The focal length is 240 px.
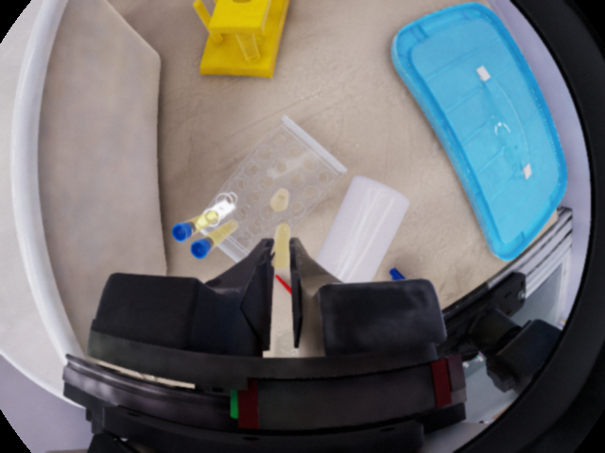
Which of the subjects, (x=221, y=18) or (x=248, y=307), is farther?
(x=221, y=18)

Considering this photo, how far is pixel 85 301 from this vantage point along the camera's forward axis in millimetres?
106

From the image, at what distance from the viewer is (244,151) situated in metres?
0.230

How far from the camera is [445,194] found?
24.8 centimetres

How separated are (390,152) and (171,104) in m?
0.241

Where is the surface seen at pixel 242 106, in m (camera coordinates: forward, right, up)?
(0.219, -0.060, 0.121)

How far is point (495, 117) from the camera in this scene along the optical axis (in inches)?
8.44

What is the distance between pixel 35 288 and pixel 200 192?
18.7cm

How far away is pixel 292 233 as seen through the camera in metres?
0.250

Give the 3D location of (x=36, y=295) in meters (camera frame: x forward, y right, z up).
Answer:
(0.063, -0.128, -0.033)

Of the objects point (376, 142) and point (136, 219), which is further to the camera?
point (376, 142)

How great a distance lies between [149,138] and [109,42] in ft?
0.353

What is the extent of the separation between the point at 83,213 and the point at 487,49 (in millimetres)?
457

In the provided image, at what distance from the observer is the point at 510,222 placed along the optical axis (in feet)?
0.814

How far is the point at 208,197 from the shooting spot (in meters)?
0.238

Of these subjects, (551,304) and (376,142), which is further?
(551,304)

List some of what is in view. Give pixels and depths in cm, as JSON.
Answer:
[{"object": "clear plastic rack", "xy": [283, 178], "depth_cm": 20.5}, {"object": "white wash bottle", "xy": [355, 221], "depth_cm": 19.7}, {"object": "blue tray", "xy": [473, 92], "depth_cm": 21.1}, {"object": "yellow test tube rack", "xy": [249, 43], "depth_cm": 15.8}]

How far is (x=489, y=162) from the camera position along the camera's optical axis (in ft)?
0.758
